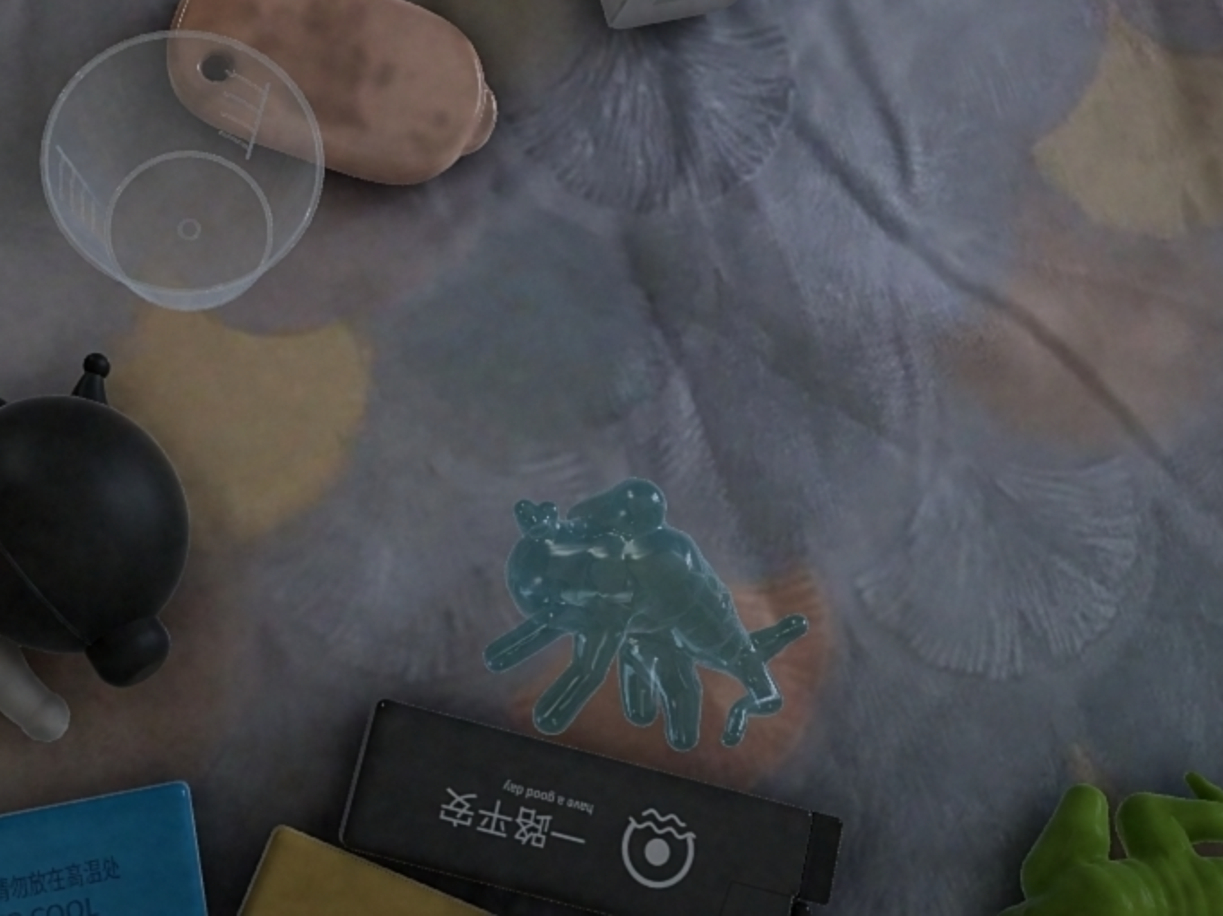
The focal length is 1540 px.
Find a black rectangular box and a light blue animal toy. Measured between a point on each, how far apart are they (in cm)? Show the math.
Black rectangular box: at (727, 838), depth ≈ 25.0 cm
Light blue animal toy: at (610, 604), depth ≈ 24.4 cm
Offset across the image ≈ 4.4 cm
Depth offset = 25.0 - 24.4 = 0.6 cm
Distance = sqrt(offset across the image^2 + depth offset^2) = sqrt(4.4^2 + 0.6^2) = 4.4 cm
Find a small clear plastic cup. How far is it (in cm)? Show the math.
Pixel: (135, 142)
Edges: (84, 65), (279, 260)
Size in pixels = sqrt((279 - 84)^2 + (260 - 65)^2) = 276 px
Physical size ≈ 4.7 cm
Depth = focal length * physical size / size in pixels = 1540 * 4.7 / 276 = 26.2 cm
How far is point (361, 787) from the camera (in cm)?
24.4
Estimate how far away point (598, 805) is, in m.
0.25
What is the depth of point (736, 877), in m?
0.25
